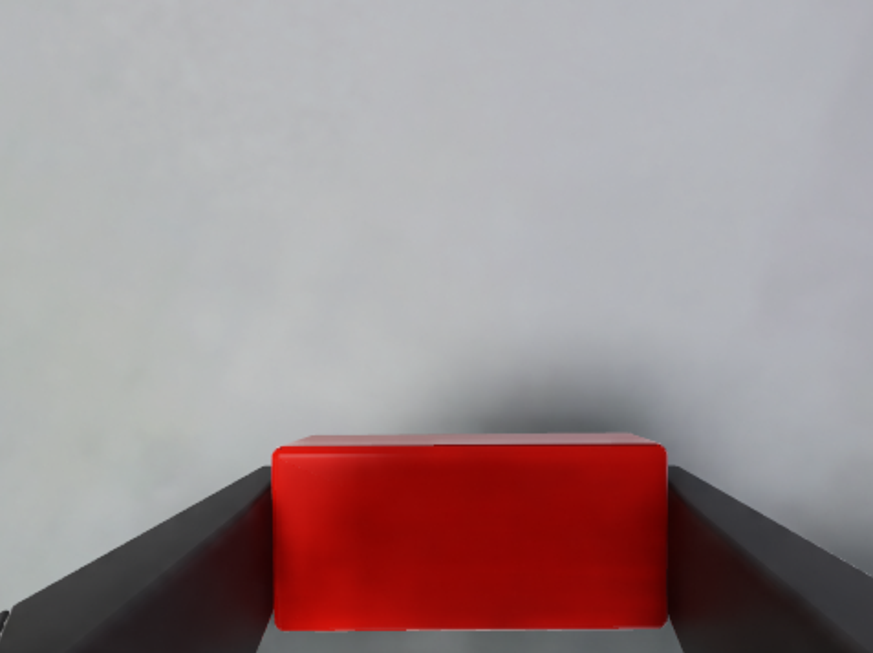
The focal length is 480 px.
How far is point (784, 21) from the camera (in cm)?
11.9
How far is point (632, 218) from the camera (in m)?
0.121
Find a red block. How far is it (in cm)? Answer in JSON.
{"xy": [506, 524], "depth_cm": 6.6}
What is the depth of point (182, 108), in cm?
12.1
